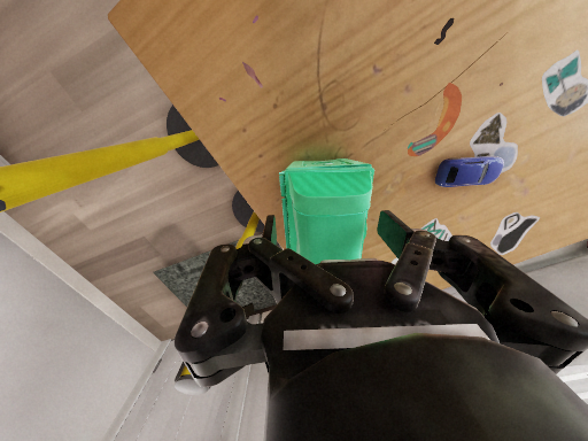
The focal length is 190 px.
The range from the camera to the blue car at (493, 165) is 0.208 m.
From the lens, pixel (360, 210) is about 0.143 m away.
Of pixel (208, 364) and pixel (224, 193), the one with the larger depth is pixel (224, 193).
Looking at pixel (445, 245) and pixel (316, 15), what sits nearer the lens is pixel (445, 245).
In this image, the depth of pixel (433, 219) is roughly 0.257 m.
In camera coordinates, pixel (199, 249) has a depth of 1.385 m.
The actual distance between pixel (208, 364) and the blue car at (493, 165) is close to 0.309 m.
Straight-line distance, pixel (360, 210) to pixel (199, 249): 1.468 m.
